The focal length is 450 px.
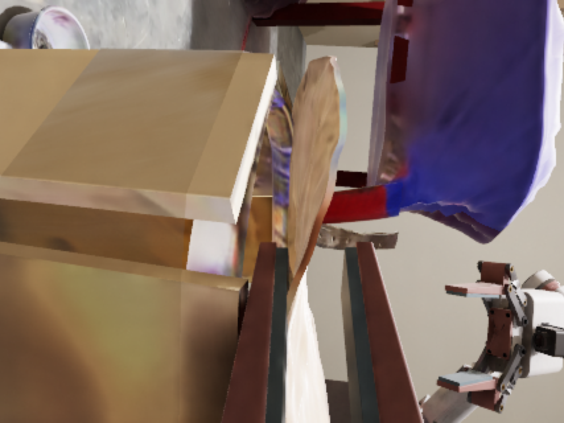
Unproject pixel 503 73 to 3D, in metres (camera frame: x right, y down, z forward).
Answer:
(0.361, -0.225, 0.718)

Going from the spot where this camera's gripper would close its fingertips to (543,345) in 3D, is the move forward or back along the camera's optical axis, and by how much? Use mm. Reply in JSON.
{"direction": "forward", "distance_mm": 281}

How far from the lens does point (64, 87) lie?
141 millimetres

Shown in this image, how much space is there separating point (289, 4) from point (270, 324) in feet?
4.56

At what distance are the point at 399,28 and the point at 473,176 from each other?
315mm

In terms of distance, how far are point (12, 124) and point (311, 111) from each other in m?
0.10

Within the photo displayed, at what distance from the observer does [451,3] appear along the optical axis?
784 millimetres

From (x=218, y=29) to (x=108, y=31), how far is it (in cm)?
50.1

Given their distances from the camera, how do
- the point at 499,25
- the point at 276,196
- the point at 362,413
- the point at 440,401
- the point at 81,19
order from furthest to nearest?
the point at 499,25 > the point at 440,401 > the point at 81,19 > the point at 276,196 > the point at 362,413

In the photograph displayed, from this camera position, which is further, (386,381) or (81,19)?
(81,19)

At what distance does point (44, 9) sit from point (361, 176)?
1.04m

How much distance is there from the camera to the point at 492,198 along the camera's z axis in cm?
72.9

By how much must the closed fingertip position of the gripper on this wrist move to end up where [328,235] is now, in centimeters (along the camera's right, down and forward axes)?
(7.6, 2.7, 70.1)

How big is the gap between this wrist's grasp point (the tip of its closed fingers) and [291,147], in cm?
12.8

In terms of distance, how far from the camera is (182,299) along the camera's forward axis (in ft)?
0.34

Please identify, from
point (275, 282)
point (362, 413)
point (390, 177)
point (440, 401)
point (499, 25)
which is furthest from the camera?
point (390, 177)

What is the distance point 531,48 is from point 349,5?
0.73 m

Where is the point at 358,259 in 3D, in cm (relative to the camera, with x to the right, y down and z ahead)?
(1.9, 1.2, 11.1)

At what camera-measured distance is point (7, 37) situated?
0.43 meters

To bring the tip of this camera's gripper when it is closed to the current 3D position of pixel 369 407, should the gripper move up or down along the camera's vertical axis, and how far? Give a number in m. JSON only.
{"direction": "down", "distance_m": 0.018}

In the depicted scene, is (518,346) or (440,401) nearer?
(518,346)

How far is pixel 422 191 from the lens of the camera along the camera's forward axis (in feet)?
2.69

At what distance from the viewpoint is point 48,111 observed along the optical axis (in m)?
0.13

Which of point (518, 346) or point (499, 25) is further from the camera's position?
point (499, 25)

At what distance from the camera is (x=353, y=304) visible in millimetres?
101

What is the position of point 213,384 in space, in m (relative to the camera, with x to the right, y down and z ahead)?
(-0.016, 0.040, 0.106)

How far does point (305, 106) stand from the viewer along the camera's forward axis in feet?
0.60
